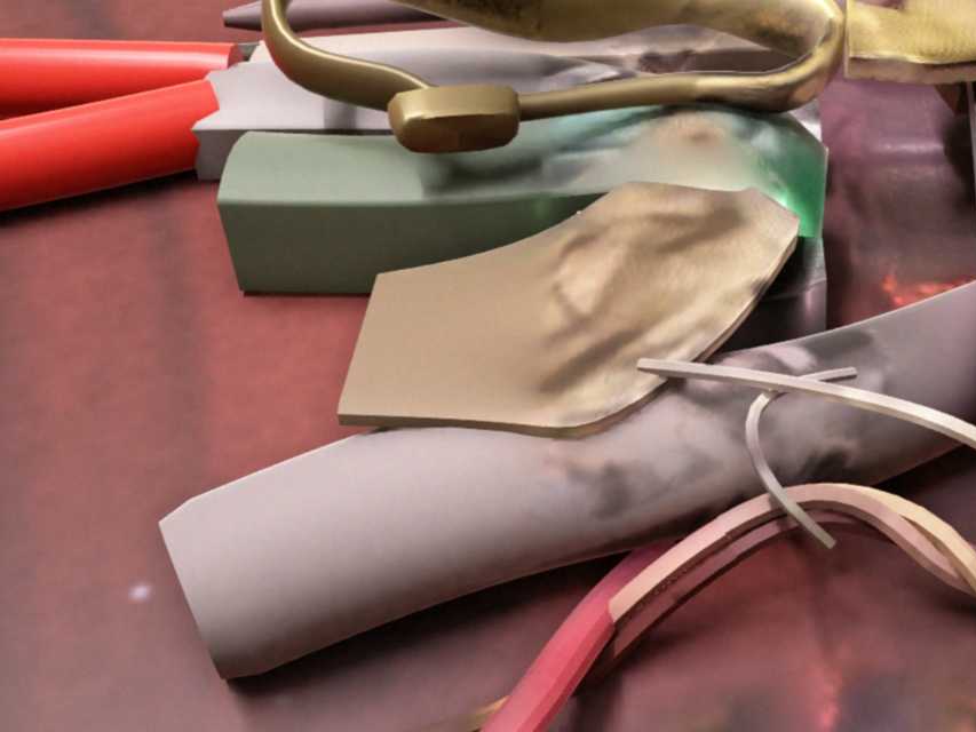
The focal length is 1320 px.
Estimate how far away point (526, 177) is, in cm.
16.2
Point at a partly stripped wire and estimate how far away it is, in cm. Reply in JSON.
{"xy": [862, 510], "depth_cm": 12.6}
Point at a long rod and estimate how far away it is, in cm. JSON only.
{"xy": [332, 564], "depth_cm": 11.9}
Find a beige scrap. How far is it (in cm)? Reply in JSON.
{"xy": [436, 348], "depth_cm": 13.3}
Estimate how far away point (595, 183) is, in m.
0.159
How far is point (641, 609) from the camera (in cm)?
12.6
